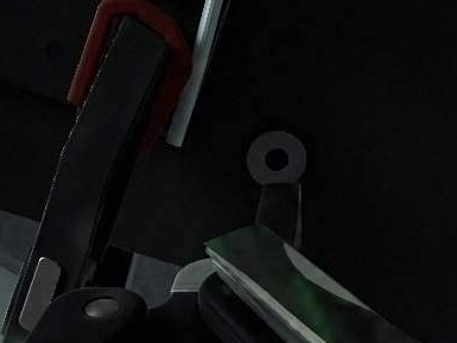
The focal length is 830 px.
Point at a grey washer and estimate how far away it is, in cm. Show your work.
Position in the image: (273, 138)
Edges: (246, 159), (306, 154)
Span in the image = √((306 − 246)² + (159 − 154)²) = 60 px
Real span ≈ 2.0 cm
Depth = focal length × real span ÷ span in the image = 830 × 2.0 ÷ 60 = 27.7 cm
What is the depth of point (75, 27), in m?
0.261
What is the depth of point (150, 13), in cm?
25.1
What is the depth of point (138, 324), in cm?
11.1
